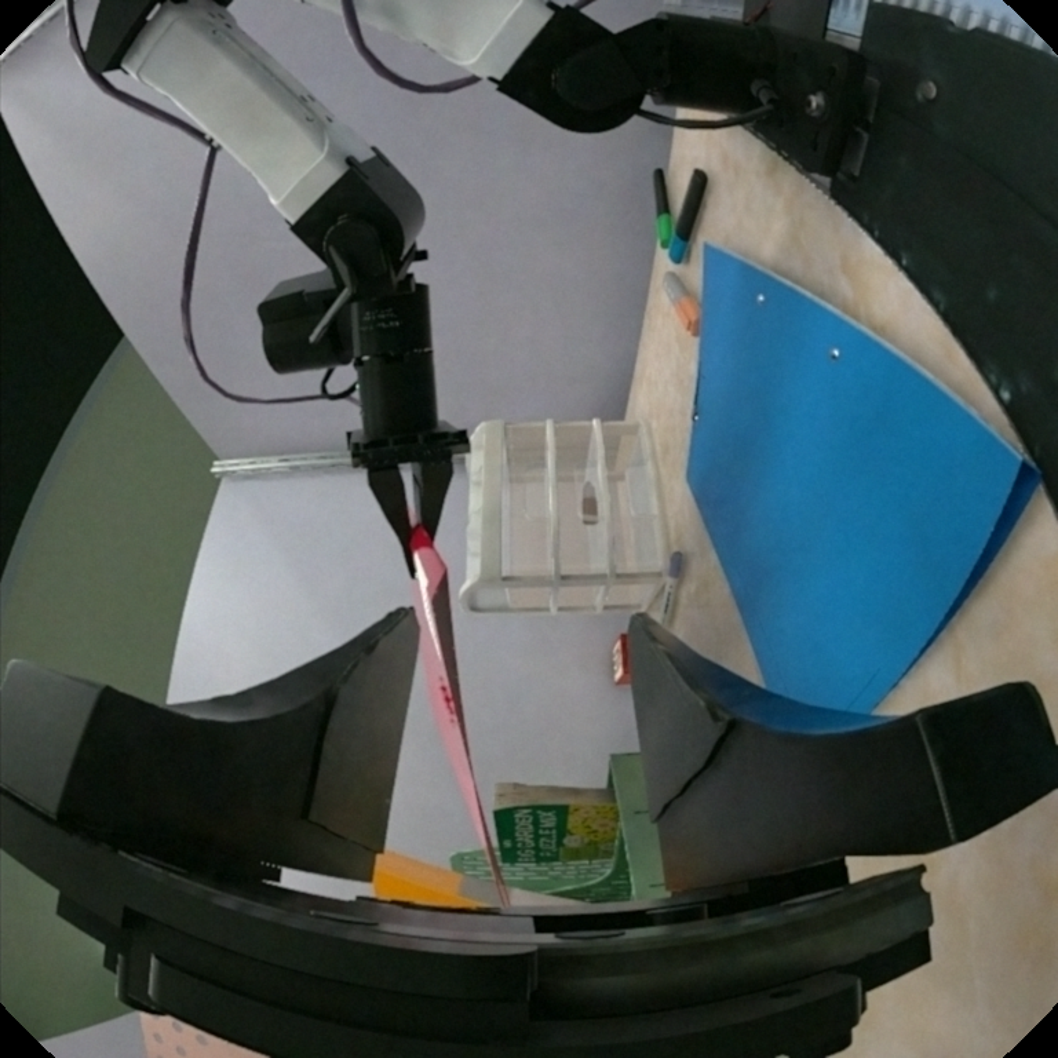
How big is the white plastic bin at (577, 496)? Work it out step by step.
Real size ≈ 25.2 cm
Edge pixels: (468, 518), (663, 515)
Size in pixels = √((663 - 468)² + (518 - 515)²) = 195 px
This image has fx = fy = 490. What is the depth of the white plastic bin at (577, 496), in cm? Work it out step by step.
Depth = focal length · real size / size in pixels = 490 · 25.2 / 195 = 63.3 cm
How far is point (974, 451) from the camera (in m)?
0.108
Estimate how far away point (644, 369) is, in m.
0.656
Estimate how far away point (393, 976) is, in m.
0.019
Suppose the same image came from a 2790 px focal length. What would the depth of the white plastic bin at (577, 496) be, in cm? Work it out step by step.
Depth = focal length · real size / size in pixels = 2790 · 25.2 / 195 = 360.6 cm
